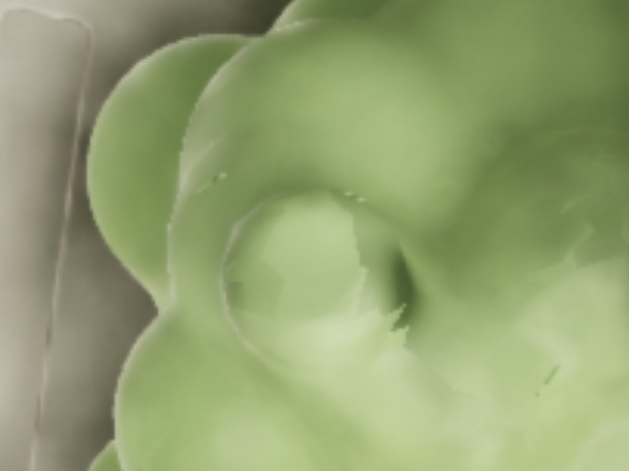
Depth of point x=258, y=460 from the viewer? Round it. Tell me briefly.
8 cm or so.

Please report the distance between the lens and point x=627, y=367. Round it. Tell me briefly.
Around 7 cm.

Give me the range from the camera to point x=367, y=209. Round it. Answer in a sentence.
The depth is 7 cm.

the depth at point x=326, y=13? Round it. Tell me briefly.
Somewhere near 10 cm.

Distance of point x=540, y=230 from camera < 5 cm?
No

